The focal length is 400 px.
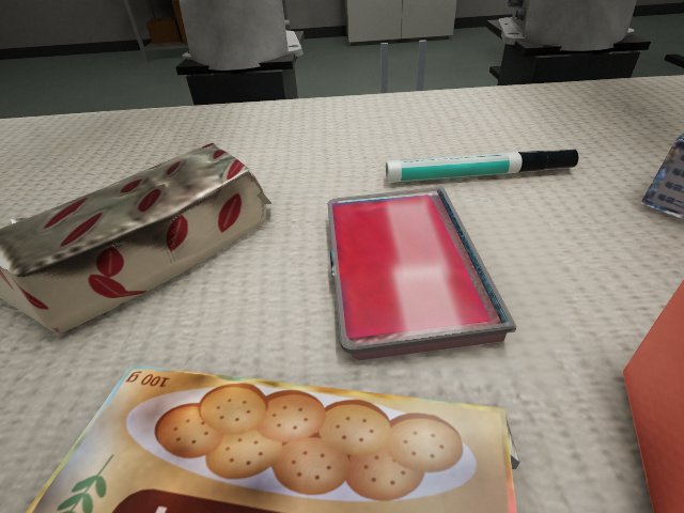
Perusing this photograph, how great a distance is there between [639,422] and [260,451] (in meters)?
0.144

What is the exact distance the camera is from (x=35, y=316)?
201mm

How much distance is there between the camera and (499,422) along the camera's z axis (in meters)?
0.138

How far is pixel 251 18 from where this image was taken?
54.8cm

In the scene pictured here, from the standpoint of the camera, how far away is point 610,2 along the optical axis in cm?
52.4

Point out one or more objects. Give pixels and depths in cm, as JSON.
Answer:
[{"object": "black marker cap", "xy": [549, 157], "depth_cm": 30.3}, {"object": "flat case", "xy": [395, 250], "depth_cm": 22.6}, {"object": "foil snack package", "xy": [183, 207], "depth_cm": 22.8}, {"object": "teal marker", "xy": [499, 159], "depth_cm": 30.2}]

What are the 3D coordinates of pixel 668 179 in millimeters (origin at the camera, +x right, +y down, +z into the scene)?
(207, -49, 252)

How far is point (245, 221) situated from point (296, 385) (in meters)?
0.138

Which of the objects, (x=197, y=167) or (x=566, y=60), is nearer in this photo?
(x=197, y=167)

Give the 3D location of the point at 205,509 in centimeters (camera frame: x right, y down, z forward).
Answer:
(-4.2, 7.8, 12.3)

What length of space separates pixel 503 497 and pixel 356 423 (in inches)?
1.98

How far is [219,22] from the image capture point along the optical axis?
0.542 metres

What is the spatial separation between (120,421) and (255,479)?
58mm

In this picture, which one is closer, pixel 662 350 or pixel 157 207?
pixel 662 350

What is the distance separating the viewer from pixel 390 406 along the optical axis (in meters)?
0.145

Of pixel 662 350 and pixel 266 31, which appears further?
pixel 266 31

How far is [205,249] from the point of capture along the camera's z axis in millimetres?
243

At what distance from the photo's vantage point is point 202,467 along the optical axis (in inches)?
5.21
